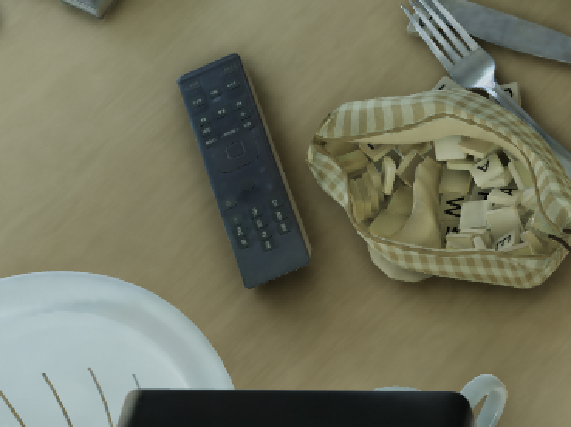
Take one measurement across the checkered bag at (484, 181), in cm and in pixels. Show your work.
True span ~ 11.2 cm
Opposite edges: (468, 279), (498, 105)
Span in pixels = sqrt((498 - 468)**2 + (279 - 105)**2) = 177 px
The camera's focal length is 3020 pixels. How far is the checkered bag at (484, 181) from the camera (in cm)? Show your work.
Depth = focal length * true span / span in pixels = 3020 * 11.2 / 177 = 191.1 cm
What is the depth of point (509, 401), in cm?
176.5
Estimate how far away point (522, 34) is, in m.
1.894
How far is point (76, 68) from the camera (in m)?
1.993
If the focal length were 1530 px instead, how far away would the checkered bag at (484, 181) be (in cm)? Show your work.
Depth = focal length * true span / span in pixels = 1530 * 11.2 / 177 = 96.8 cm
